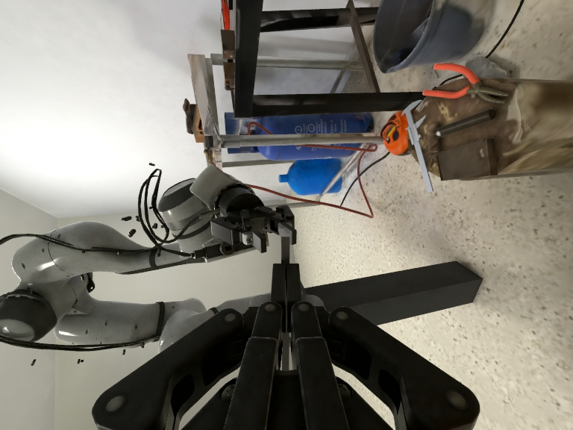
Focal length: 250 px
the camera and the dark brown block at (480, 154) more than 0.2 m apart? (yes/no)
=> yes
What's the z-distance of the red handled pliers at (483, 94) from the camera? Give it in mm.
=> Relative to the camera, the red handled pliers at (483, 94) sits at a depth of 451 mm.
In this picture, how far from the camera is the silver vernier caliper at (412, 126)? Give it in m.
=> The distance from the camera to the silver vernier caliper at (412, 126) is 0.621 m.
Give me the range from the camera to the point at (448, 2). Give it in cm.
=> The point at (448, 2) lies at roughly 70.8 cm from the camera.
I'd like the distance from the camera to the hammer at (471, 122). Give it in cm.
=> The hammer at (471, 122) sits 46.6 cm from the camera.
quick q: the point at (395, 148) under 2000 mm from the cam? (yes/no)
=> yes
